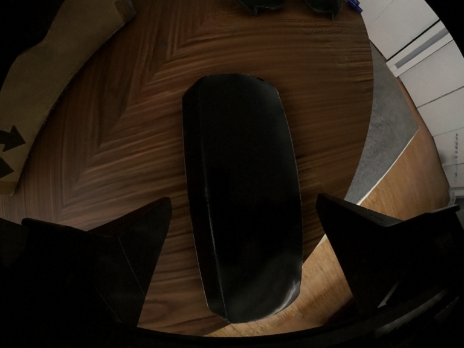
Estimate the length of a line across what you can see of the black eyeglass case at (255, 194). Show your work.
Physical size ≈ 6.4 cm
Endpoints: (189, 203), (300, 189)
Size in the image = √((300 - 189)² + (203 - 189)²) = 112 px
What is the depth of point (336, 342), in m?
0.022
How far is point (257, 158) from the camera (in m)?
0.103
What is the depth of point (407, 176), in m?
1.220
